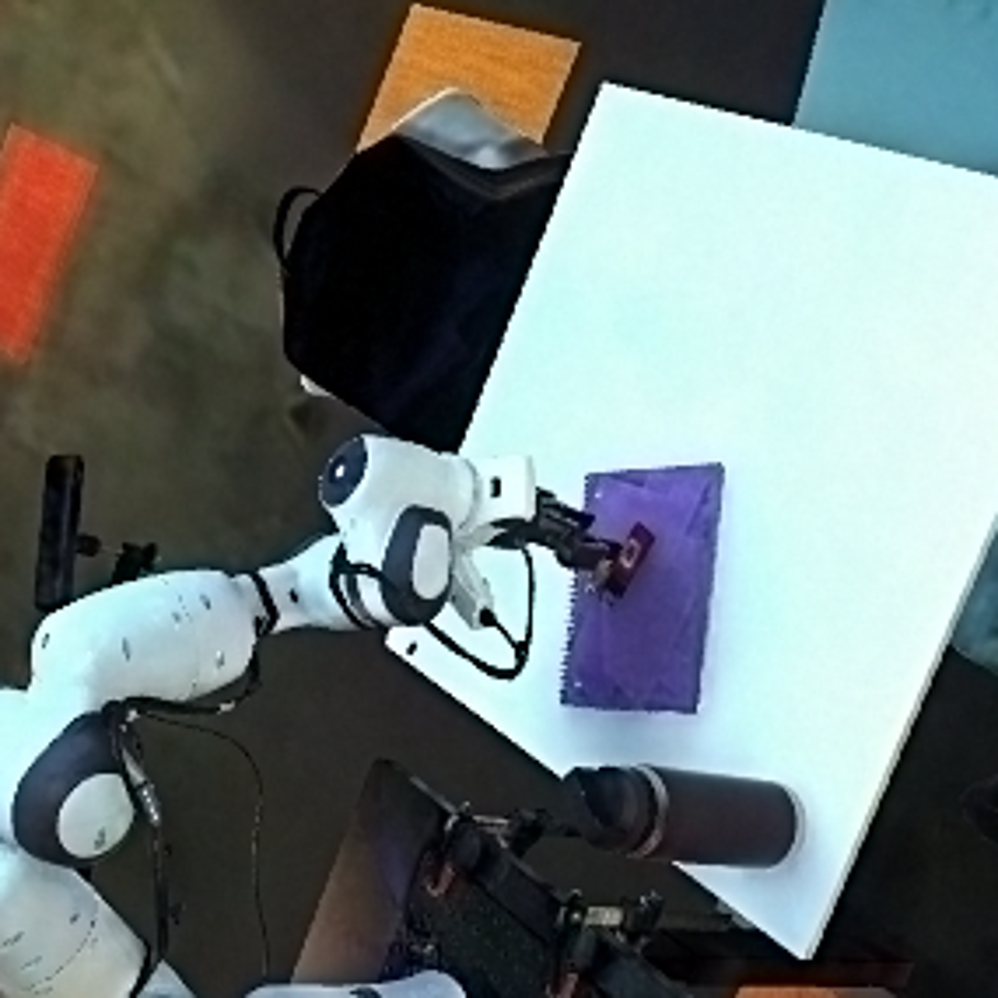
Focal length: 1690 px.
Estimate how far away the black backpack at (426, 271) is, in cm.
207.4
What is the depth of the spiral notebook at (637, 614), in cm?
184.4
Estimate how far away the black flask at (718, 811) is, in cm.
154.1
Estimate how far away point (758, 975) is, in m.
2.028
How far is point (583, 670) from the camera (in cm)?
187.6
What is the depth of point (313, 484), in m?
3.616
